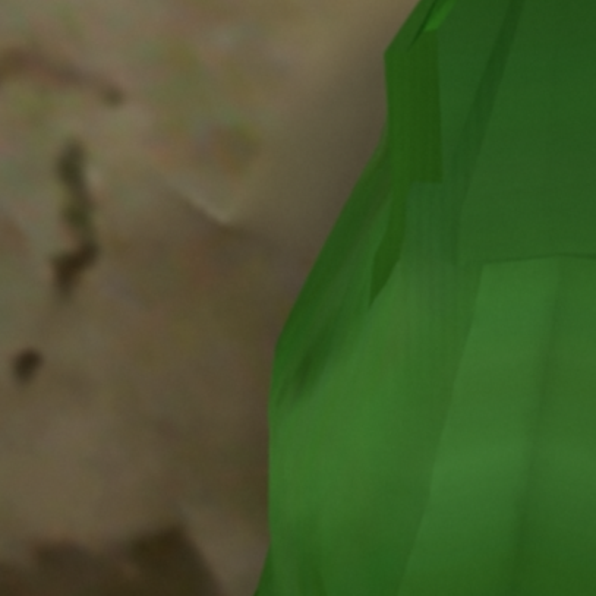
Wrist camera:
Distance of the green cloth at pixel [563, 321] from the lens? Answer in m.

0.084 metres

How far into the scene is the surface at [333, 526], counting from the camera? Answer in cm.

9.5 centimetres

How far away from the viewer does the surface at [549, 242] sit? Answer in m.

0.082 metres

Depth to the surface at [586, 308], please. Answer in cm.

8.2 centimetres

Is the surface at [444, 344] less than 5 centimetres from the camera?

no

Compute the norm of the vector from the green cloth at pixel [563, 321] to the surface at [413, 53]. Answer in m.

0.030 metres

